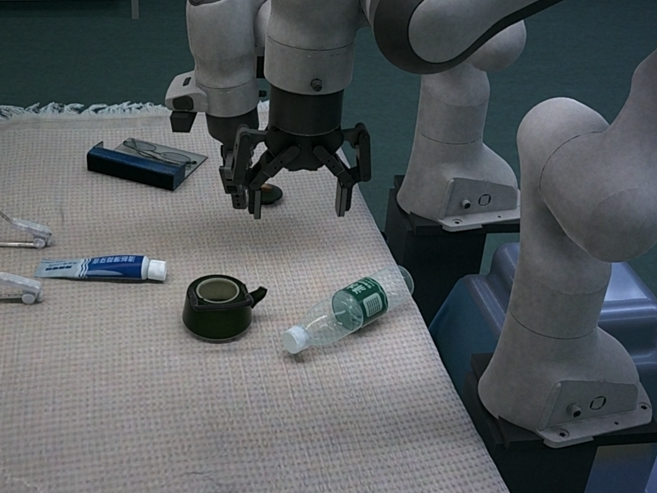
**Question:** In this image, is the spot at pixel x=76, y=180 over 400cm away from the camera?
**Answer:** Nope.

**Question:** For this image, determine the depth of the clear plastic water bottle at x=360, y=295. A rough figure will do.
**Answer:** About 140cm.

**Question:** Ranking the silver metal folding stand at x=18, y=281 and the black rimmed eyeglasses at x=132, y=145 by distance from the camera, which comes out farther?
**Answer:** The black rimmed eyeglasses.

**Question:** Where along the depth axis is the dark round container at x=213, y=309, counting from the camera? A rough figure will do.
**Answer:** About 132cm.

**Question:** distance between the black rimmed eyeglasses at x=132, y=145 and the dark round container at x=213, y=309? A rough figure will do.
**Answer:** About 58cm.

**Question:** Estimate the distance from the camera to the spot at pixel x=655, y=79. A rough figure will do.
**Answer:** About 107cm.

**Question:** Which is the far one, the spot at pixel x=583, y=361 or the spot at pixel x=633, y=202?
**Answer:** The spot at pixel x=583, y=361.

